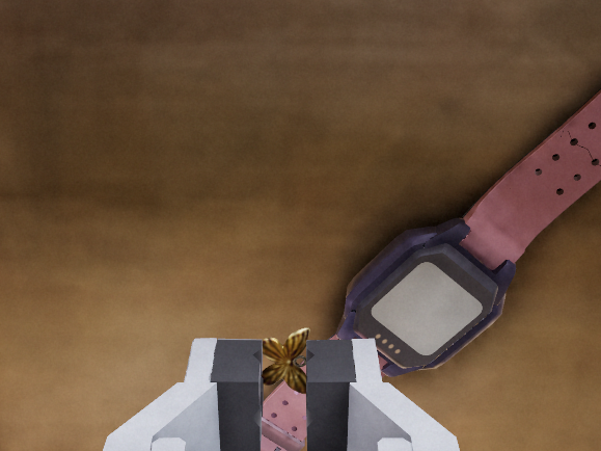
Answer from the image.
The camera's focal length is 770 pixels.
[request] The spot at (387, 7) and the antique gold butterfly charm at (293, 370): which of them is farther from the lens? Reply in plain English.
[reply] The spot at (387, 7) is farther.
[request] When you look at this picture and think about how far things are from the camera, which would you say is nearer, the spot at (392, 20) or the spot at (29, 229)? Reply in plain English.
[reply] The spot at (392, 20) is in front.
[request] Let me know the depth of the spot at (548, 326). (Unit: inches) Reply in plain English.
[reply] Looks like 10.9 inches.
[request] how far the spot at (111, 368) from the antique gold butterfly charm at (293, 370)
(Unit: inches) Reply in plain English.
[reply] It's about 5.9 inches.
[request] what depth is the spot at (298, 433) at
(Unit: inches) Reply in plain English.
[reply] The camera is 11.8 inches from the spot at (298, 433).
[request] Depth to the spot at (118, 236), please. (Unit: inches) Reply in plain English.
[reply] The spot at (118, 236) sits about 10.6 inches away.
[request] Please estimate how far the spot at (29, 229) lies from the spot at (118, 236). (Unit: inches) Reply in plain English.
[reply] Approximately 1.2 inches.
